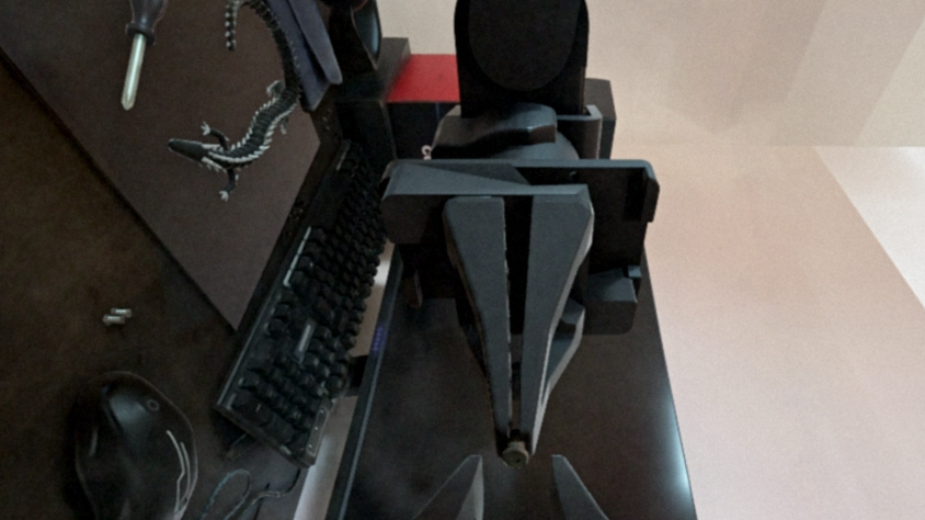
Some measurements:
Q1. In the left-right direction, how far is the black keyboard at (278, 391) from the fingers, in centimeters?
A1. left: 23.8 centimeters

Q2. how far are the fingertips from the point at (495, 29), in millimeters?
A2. approximately 174 millimeters

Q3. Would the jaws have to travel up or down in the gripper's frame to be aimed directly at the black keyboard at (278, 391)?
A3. down

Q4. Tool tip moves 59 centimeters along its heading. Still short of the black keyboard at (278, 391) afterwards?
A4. no

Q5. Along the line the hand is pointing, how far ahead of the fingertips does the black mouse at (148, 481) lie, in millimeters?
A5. approximately 135 millimeters

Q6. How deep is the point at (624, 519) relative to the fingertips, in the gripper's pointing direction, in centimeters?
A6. approximately 20.9 centimeters

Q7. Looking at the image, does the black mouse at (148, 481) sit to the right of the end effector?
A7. no

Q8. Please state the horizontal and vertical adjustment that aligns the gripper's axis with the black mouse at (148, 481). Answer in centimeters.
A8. left: 23.1 centimeters; down: 12.7 centimeters

